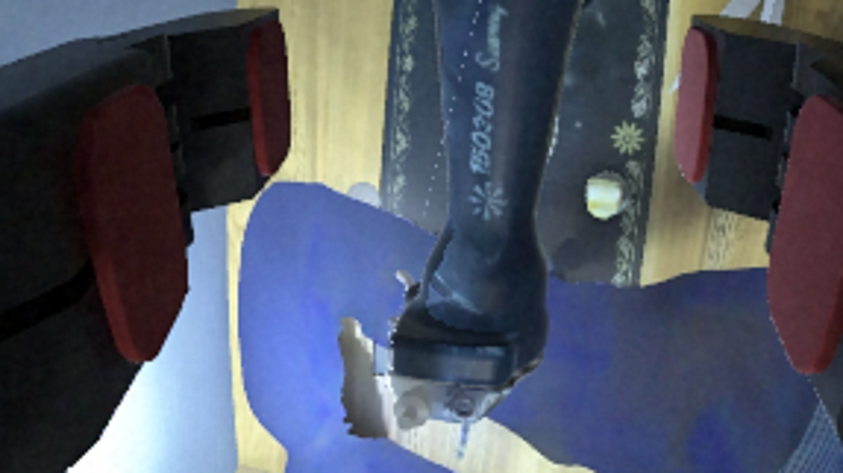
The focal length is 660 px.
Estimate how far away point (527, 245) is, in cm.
27.8
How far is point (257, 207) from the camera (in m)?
0.458
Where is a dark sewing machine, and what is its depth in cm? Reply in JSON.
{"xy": [483, 145], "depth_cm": 26.1}
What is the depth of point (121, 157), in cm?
7.0
